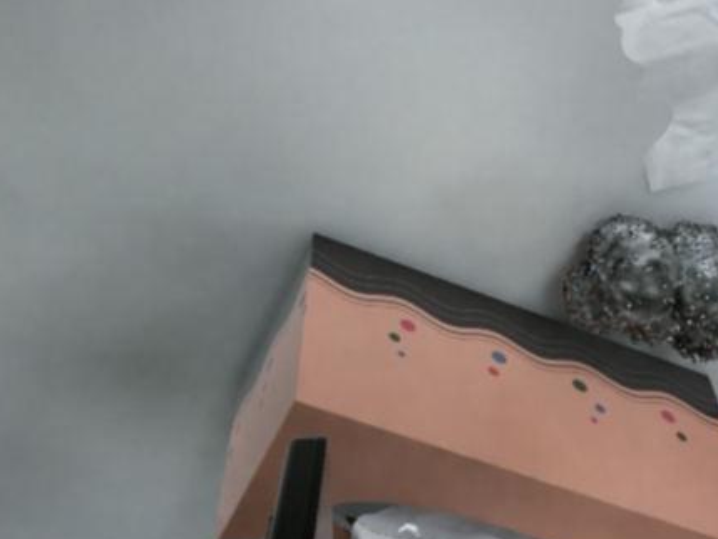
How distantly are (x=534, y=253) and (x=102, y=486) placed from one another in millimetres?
314

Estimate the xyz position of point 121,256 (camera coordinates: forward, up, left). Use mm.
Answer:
(495, 7, 124)

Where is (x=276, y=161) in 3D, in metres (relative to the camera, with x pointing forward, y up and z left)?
(0.459, 0.052, 0.040)

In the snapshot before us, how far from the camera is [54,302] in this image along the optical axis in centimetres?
51.5

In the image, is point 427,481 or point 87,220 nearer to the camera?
point 427,481

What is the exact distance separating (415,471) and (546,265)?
0.141 metres

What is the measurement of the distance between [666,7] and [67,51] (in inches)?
10.33

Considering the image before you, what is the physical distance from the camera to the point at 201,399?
556mm

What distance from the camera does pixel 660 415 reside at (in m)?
0.484

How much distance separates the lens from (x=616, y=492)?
42.5 centimetres

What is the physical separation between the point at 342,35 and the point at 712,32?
159 mm

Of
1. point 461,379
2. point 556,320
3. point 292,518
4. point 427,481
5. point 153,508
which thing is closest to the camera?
point 292,518

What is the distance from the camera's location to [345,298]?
451mm

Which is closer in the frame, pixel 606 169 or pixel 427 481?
pixel 427 481

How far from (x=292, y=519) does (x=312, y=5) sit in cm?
32.1

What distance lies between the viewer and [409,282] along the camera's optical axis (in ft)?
1.586

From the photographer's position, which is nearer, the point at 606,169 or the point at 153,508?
the point at 606,169

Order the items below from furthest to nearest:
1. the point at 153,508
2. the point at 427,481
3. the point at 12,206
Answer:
1. the point at 153,508
2. the point at 12,206
3. the point at 427,481

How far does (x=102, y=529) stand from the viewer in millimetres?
631

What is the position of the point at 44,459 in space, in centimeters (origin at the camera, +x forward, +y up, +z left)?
(59.1, -11.9, 19.7)

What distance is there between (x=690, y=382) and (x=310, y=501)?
17.01 inches

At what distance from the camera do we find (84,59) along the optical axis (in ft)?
1.408

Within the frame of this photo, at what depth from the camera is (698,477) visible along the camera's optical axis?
0.458 meters
